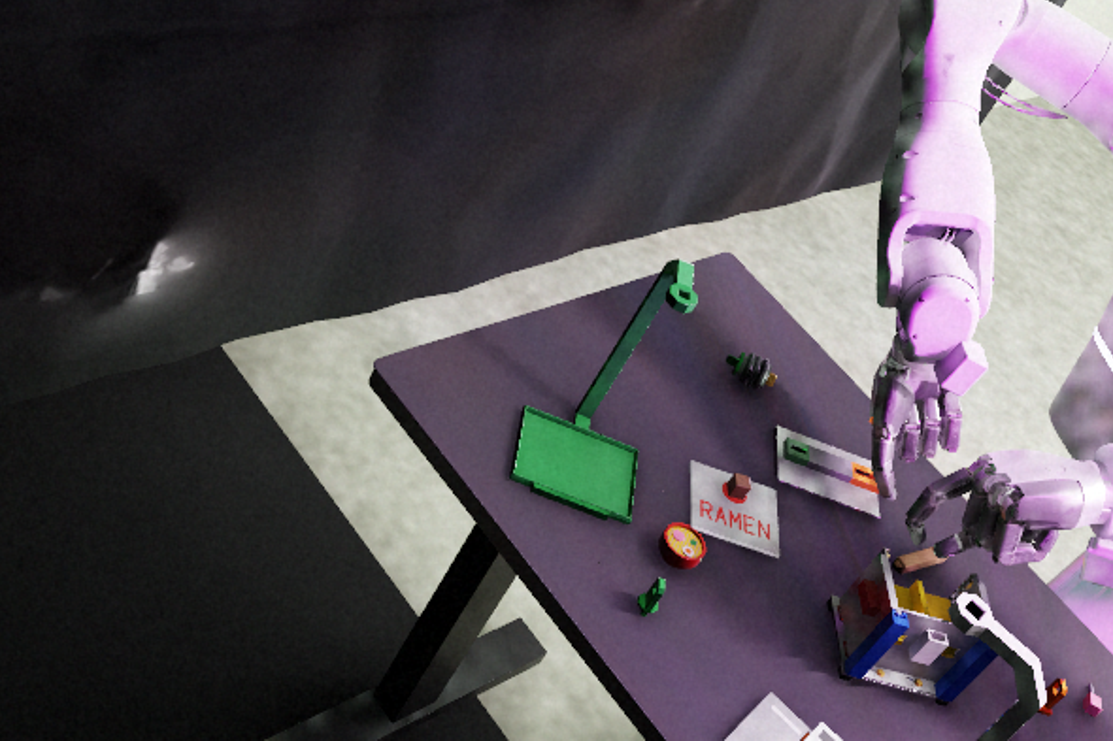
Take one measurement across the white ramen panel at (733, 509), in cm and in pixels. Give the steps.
True size ≈ 10.1 cm
Opposite edges: (690, 494), (776, 524)
Apparent size = √((776 − 690)² + (524 − 494)²) = 91 px
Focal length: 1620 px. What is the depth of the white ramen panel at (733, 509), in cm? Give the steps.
Distance = focal length × true size / apparent size = 1620 × 10.1 / 91 = 179.8 cm
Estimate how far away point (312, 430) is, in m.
2.615
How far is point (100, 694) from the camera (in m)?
2.130
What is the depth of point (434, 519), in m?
2.585
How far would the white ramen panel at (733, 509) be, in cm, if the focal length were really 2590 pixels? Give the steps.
Distance = focal length × true size / apparent size = 2590 × 10.1 / 91 = 287.5 cm
